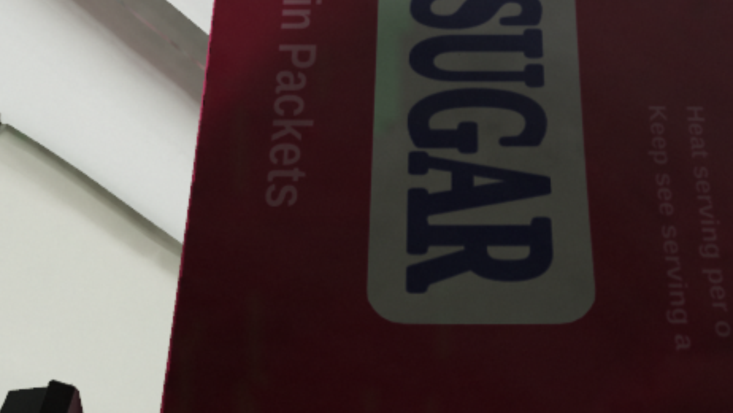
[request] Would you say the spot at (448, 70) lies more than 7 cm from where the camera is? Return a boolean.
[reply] True
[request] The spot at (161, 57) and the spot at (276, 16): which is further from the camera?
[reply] spot at (161, 57)
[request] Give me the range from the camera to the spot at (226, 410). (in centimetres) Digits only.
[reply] 15
